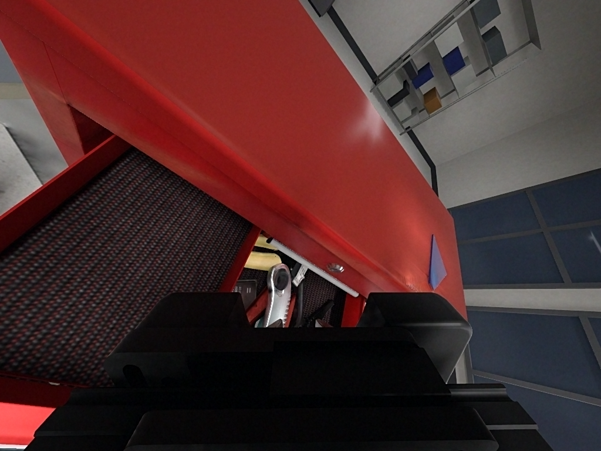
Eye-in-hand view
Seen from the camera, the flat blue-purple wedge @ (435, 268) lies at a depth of 30 centimetres.
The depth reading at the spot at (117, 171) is 18 centimetres.
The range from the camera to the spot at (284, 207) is 17 centimetres.
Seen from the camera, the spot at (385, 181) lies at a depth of 27 centimetres.
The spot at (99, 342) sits 15 centimetres from the camera.
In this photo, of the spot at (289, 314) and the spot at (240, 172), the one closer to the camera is the spot at (240, 172).
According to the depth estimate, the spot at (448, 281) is 33 centimetres from the camera.
